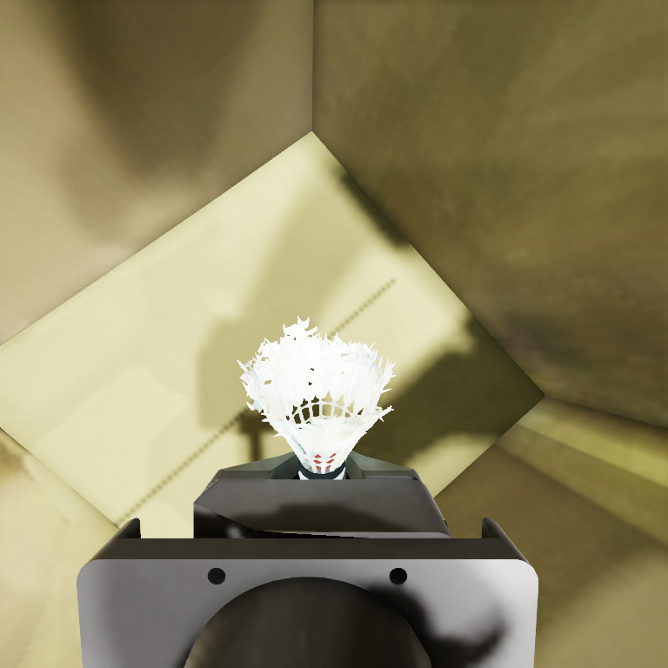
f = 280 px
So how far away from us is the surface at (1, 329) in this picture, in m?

Approximately 0.206 m

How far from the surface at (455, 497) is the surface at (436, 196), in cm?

Approximately 23.5 cm

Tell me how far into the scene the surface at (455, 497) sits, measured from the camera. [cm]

Approximately 23.7 cm

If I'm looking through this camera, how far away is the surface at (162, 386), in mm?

Approximately 232 mm

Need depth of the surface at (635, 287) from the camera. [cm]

Approximately 12.7 cm

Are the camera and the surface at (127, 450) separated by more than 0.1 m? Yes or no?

Yes

